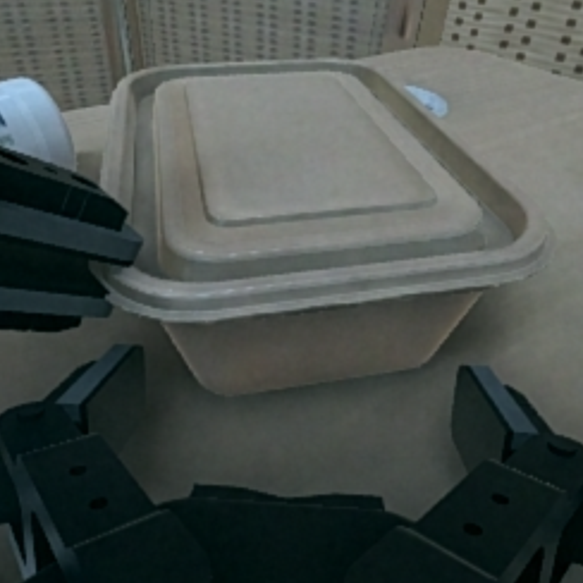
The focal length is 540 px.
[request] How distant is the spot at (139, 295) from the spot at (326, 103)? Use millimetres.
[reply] 122 millimeters.
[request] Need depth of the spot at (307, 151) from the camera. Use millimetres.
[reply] 172 millimeters.
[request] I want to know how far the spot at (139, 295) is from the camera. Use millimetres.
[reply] 120 millimeters.
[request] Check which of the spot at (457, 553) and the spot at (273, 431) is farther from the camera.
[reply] The spot at (273, 431).
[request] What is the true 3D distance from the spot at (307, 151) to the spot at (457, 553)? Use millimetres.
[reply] 132 millimeters.
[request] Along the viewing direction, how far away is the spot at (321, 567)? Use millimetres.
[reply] 72 millimeters.
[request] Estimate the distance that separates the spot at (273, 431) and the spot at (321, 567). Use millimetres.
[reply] 90 millimeters.
